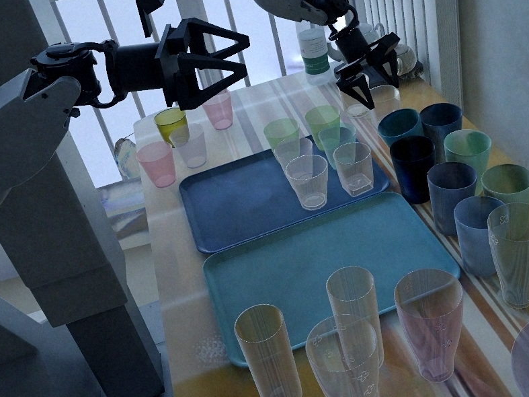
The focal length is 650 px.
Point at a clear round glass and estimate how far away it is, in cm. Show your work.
Location: (309, 181)
Opposite edges: (306, 154), (306, 209)
Apparent span = 209 - 154 = 55 px
True span ≈ 10.1 cm
Distance = focal length × true span / apparent span = 650 × 10.1 / 55 = 119.4 cm
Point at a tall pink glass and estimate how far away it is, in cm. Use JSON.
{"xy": [433, 350], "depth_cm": 80.1}
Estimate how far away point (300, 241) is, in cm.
112.8
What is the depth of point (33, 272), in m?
1.221
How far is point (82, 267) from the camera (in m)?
1.247
